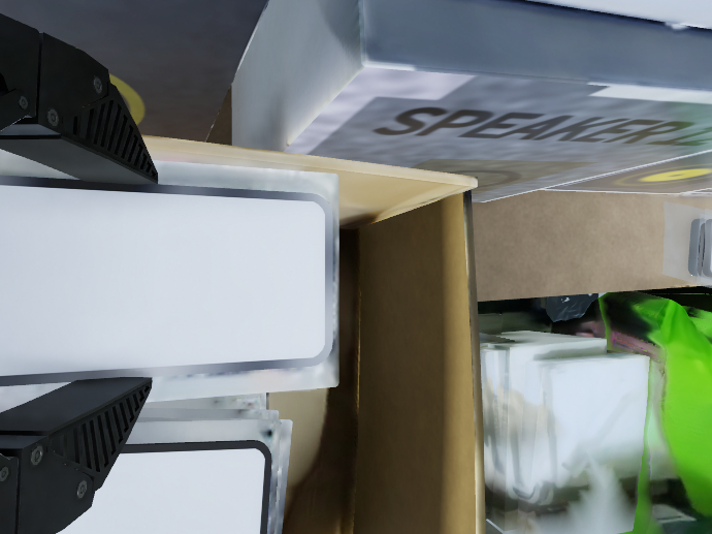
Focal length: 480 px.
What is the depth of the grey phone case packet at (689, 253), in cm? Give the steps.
Actual size ≈ 10.3 cm
Opposite edges: (689, 281), (690, 206)
Size in pixels = √((690 - 689)² + (281 - 206)²) = 75 px
Distance from the camera = focal length · actual size / size in pixels = 480 · 10.3 / 75 = 65.9 cm
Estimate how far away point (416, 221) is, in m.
0.35
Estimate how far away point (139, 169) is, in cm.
17.8
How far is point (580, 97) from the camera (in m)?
0.20
